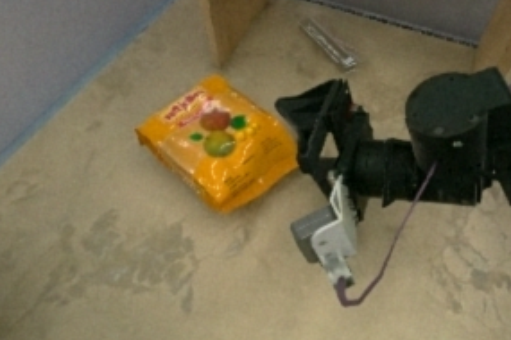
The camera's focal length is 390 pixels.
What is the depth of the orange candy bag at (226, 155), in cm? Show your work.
Actual size ≈ 15.9 cm
Opposite edges: (182, 96), (258, 196)
Size in the image = √((258 − 182)² + (196 − 96)²) = 126 px
Distance from the camera = focal length × actual size / size in the image = 390 × 15.9 / 126 = 49.2 cm
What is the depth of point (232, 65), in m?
0.617
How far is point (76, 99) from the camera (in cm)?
57.7
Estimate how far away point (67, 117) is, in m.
0.559
